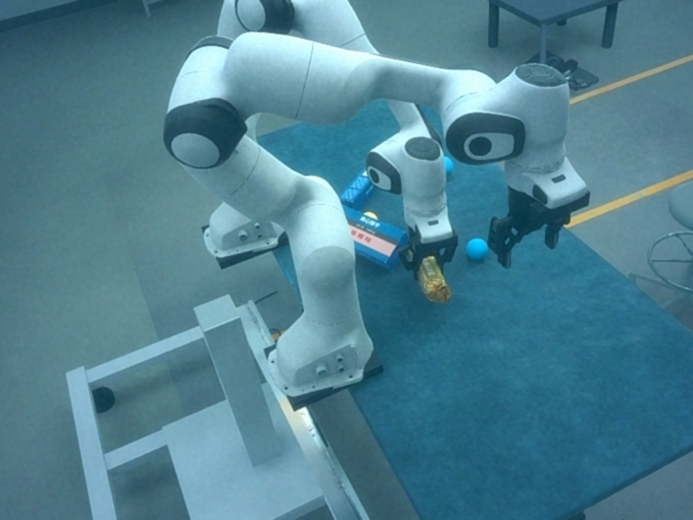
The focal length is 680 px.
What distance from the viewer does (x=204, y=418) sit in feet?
6.753

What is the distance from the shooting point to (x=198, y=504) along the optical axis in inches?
72.63

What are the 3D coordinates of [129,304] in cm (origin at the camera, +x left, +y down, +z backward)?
(87.3, 18.0, -275.1)

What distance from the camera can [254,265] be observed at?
284.5 cm

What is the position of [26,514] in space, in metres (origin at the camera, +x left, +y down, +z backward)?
(0.976, 0.775, -2.086)

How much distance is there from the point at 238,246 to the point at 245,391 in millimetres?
365

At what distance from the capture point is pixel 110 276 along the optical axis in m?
2.898

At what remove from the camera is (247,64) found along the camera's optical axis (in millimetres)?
904

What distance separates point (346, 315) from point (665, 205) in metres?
2.042

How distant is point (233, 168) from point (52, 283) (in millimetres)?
2146

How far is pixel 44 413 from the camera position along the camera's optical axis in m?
2.374

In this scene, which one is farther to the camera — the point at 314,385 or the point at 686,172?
the point at 686,172

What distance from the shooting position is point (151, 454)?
6.600 feet

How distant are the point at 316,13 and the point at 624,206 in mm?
2016

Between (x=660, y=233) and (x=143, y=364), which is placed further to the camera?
(x=660, y=233)

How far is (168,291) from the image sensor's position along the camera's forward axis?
9.141 ft

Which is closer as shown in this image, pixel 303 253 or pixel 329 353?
pixel 303 253
